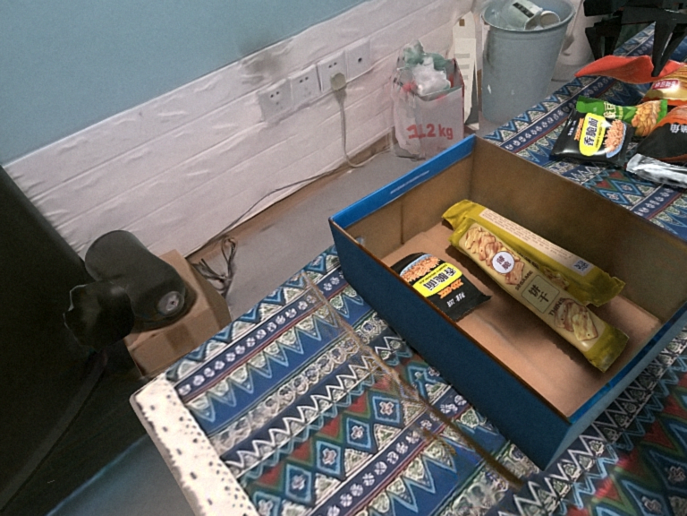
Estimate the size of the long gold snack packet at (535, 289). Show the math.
True span ≈ 23.0 cm
Endpoints: (457, 227), (618, 356)
Span in the image = √((618 − 457)² + (356 − 227)²) = 206 px
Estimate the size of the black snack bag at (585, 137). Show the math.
True span ≈ 10.3 cm
Endpoints: (561, 131), (626, 147)
Span in the image = √((626 − 561)² + (147 − 131)²) = 67 px
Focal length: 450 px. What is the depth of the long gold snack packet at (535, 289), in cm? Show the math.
Distance = focal length × true span / span in the image = 450 × 23.0 / 206 = 50.2 cm
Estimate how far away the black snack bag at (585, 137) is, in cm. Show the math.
Distance = focal length × true span / span in the image = 450 × 10.3 / 67 = 69.2 cm
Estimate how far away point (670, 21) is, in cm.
61.1
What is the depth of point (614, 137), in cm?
67.2
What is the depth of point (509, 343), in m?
0.50
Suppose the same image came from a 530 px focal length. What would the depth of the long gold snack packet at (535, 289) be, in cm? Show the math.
Distance = focal length × true span / span in the image = 530 × 23.0 / 206 = 59.2 cm
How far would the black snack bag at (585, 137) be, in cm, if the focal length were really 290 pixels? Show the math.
Distance = focal length × true span / span in the image = 290 × 10.3 / 67 = 44.6 cm
